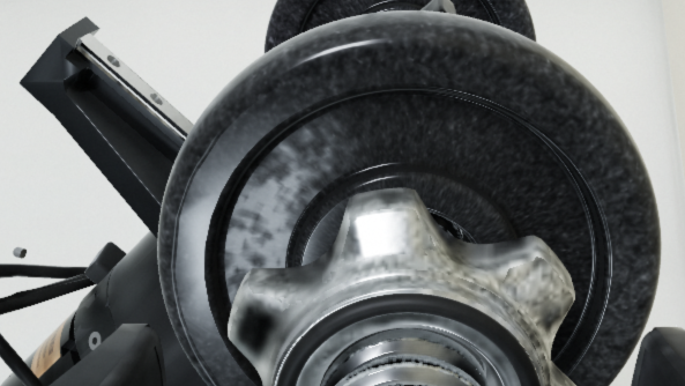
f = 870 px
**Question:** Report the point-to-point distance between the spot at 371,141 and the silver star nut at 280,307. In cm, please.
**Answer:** 4.0

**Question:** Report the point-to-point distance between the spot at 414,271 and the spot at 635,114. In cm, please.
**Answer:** 82.8

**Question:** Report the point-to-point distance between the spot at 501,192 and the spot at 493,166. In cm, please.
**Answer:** 0.5

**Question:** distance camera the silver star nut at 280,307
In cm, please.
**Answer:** 12.4

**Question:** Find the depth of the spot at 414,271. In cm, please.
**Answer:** 11.7

